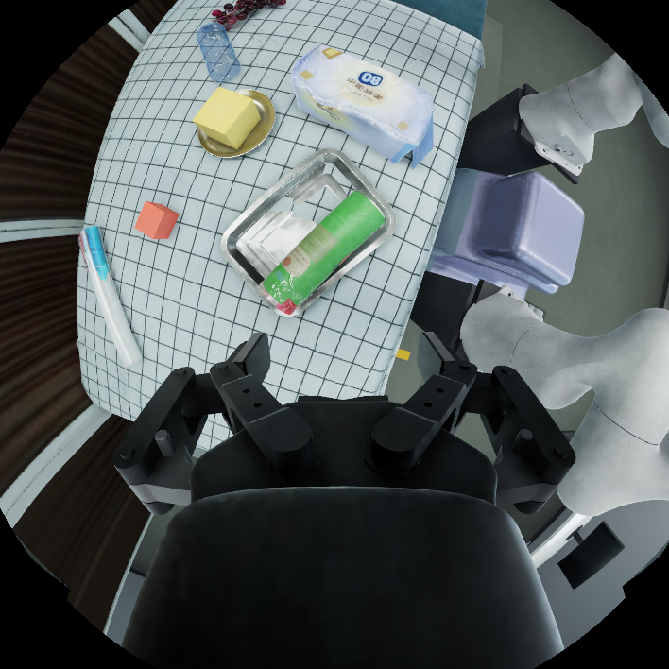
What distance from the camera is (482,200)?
0.528m

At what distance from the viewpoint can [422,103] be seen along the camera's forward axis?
0.257 meters

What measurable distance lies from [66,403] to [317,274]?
690mm

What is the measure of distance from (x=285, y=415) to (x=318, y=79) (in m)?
0.402

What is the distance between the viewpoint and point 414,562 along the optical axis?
0.019 m

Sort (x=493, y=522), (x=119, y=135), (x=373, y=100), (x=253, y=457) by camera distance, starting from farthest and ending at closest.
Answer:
(x=119, y=135), (x=373, y=100), (x=253, y=457), (x=493, y=522)

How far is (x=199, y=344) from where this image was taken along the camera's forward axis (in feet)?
1.499

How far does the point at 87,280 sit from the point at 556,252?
99.9 centimetres

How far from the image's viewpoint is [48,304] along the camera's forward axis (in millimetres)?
377

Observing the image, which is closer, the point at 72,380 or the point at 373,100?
the point at 373,100

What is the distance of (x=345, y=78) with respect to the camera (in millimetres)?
244

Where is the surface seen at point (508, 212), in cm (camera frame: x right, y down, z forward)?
(36.0, -25.4, 43.1)

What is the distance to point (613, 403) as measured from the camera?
154 mm

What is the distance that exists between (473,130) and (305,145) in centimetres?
51.5

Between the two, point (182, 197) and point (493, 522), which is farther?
point (182, 197)

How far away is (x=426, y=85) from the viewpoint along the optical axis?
0.316 metres

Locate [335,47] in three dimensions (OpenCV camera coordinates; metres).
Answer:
(-0.005, -0.528, 0.288)

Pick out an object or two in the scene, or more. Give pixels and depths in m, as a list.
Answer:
- red-orange block (157, 226): 0.338 m
- clear blue plastic bottle (214, 58): 0.240 m
- green can (347, 218): 0.341 m
- yellow block (231, 110): 0.271 m
- plate (205, 141): 0.334 m
